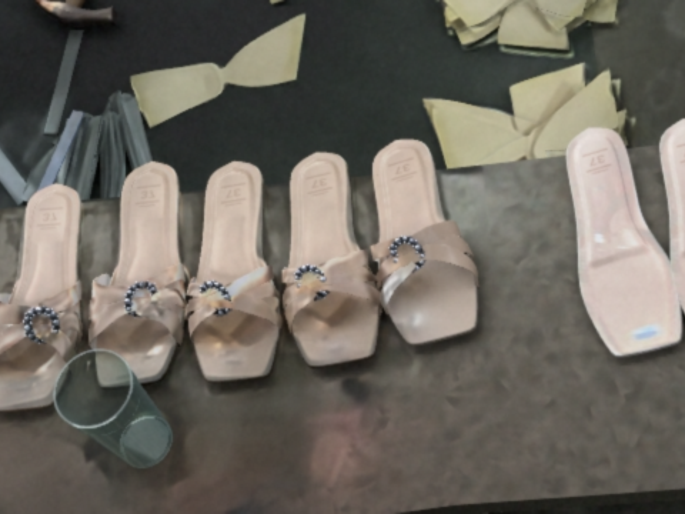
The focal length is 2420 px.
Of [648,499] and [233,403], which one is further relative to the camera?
[233,403]

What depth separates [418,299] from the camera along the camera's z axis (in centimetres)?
232.9

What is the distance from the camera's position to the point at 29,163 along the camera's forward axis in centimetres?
278.1

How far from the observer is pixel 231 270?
2.403 meters

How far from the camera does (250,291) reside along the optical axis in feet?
7.732

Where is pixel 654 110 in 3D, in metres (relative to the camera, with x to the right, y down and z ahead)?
(0.331, -0.155, 2.574)

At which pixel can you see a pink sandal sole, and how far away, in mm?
(618, 242), 2293 mm

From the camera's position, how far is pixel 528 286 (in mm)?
2311

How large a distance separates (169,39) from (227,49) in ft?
0.252

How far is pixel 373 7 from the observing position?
8.969 feet

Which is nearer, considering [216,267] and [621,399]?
[621,399]

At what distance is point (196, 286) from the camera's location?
7.783 ft

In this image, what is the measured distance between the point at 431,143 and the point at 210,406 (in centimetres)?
44.9

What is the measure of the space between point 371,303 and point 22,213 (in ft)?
1.356

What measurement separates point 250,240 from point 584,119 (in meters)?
0.407

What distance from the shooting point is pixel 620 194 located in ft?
7.592

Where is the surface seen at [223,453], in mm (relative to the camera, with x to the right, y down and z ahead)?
(-115, 189, 2329)

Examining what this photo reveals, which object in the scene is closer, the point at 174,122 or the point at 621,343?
the point at 621,343

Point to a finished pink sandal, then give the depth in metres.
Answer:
(324, 229), 2.392 metres
